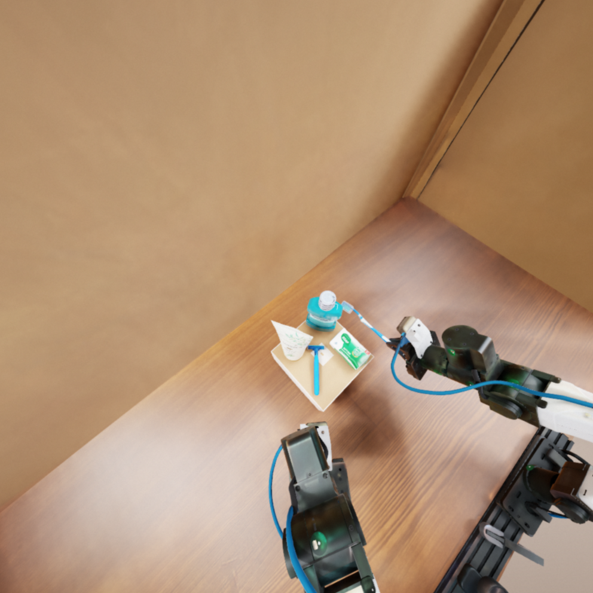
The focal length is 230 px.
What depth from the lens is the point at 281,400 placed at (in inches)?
24.25

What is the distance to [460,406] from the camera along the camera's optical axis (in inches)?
23.99

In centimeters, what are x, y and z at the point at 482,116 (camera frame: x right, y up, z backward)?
(50.7, 48.9, -63.2)

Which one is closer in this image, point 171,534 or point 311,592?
point 311,592

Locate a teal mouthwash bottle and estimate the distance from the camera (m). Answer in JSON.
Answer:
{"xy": [322, 324], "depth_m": 0.545}

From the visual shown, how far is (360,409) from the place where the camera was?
0.606 meters

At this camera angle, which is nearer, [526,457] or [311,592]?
[311,592]

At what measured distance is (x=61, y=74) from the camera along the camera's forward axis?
6.62 inches

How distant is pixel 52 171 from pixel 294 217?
1.227 feet

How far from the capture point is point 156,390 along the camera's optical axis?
2.060ft

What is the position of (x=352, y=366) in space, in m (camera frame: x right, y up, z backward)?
(0.131, -0.166, -0.537)

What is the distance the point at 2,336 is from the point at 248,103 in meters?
0.402

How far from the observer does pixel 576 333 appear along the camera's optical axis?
2.265 ft

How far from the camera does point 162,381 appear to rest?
2.044ft

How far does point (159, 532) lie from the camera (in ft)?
1.655

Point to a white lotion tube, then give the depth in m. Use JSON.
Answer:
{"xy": [296, 339], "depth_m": 0.395}

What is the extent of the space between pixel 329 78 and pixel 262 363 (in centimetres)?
61.9

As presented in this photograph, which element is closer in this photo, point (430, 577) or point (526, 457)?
point (430, 577)

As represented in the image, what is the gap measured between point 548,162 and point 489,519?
2.830 ft
